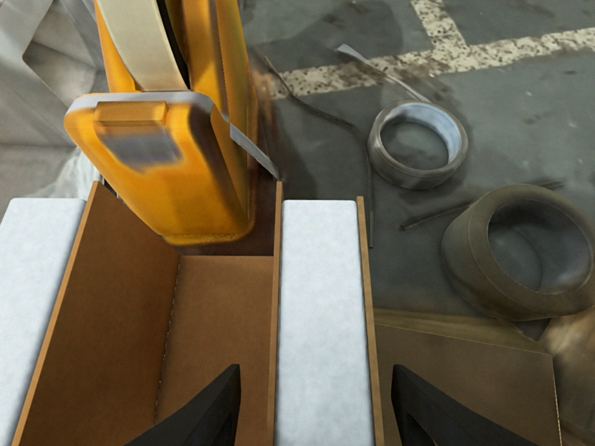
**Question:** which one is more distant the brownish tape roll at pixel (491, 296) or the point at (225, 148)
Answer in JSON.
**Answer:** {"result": "brownish tape roll at pixel (491, 296)"}

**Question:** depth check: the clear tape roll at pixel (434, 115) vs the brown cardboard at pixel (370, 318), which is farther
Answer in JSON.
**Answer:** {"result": "clear tape roll"}

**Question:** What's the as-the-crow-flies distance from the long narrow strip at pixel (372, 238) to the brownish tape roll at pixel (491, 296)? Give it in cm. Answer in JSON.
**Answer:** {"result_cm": 9.9}

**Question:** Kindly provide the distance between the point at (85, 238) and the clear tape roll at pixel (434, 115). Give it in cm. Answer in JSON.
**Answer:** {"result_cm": 31.6}

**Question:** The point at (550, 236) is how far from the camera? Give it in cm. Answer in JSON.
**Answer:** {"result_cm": 25.4}

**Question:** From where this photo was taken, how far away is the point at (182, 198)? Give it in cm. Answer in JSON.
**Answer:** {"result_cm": 16.8}

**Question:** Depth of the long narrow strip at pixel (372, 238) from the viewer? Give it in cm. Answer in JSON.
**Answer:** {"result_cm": 27.3}

